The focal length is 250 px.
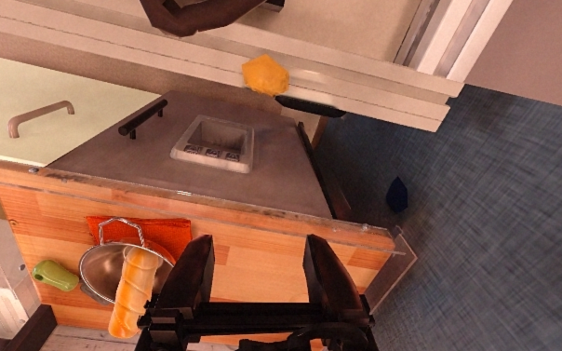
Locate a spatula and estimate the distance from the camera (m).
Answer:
[48, 276], 0.232 m

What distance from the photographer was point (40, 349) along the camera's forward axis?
27.0 centimetres

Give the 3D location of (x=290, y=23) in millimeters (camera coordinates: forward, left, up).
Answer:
(211, -6, 120)

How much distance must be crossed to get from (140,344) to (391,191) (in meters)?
0.331

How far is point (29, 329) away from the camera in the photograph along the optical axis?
251 millimetres

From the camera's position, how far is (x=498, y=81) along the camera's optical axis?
72.5cm

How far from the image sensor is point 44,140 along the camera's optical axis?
315mm

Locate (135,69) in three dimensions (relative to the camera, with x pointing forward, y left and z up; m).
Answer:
(0.626, 0.377, 0.268)

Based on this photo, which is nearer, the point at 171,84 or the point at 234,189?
the point at 234,189

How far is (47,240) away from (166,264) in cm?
12.3

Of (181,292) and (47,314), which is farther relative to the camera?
(47,314)

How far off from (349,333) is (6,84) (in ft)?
2.252

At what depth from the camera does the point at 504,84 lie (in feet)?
2.394

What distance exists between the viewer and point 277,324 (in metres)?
0.098

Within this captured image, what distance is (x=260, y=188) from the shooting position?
0.321m

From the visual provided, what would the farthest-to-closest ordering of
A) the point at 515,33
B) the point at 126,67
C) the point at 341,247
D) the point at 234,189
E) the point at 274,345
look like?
the point at 515,33 → the point at 126,67 → the point at 234,189 → the point at 341,247 → the point at 274,345

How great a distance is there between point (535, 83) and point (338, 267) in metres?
0.932

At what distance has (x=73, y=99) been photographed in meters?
0.461
